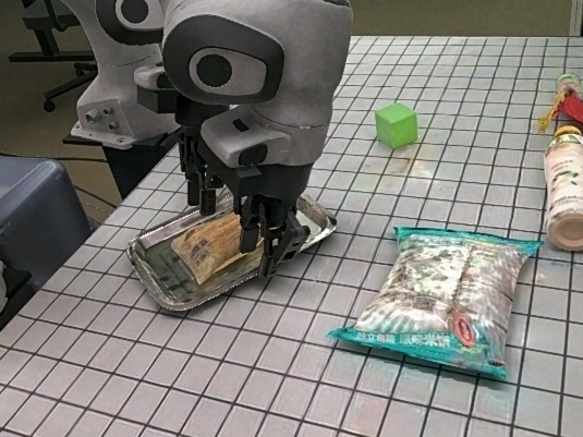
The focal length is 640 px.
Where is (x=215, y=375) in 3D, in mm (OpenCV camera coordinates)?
(-82, 168, 691)

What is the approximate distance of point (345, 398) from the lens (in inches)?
25.20

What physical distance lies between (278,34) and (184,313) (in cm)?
36.5

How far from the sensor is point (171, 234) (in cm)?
89.8

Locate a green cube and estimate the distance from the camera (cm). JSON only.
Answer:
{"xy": [401, 117], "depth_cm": 96.8}

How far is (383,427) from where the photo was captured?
0.607 metres

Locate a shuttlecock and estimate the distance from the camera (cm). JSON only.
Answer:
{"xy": [563, 87], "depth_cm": 100.3}

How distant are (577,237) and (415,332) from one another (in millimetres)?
237

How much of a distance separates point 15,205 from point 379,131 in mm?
583

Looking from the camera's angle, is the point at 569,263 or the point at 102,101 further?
the point at 102,101

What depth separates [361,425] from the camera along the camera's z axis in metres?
0.613

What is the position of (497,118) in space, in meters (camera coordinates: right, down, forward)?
(0.332, -0.162, 1.020)

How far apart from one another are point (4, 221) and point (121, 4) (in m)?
0.415

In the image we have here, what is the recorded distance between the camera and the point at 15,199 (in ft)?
3.317

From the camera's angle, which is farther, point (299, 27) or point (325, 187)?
point (325, 187)

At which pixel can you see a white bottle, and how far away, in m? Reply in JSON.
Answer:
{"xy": [567, 214], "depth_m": 0.717}

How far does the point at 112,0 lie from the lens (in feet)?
2.489

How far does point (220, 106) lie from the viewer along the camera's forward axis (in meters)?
0.846

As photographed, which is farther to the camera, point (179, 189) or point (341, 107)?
point (341, 107)

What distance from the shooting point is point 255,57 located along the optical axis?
0.569 m
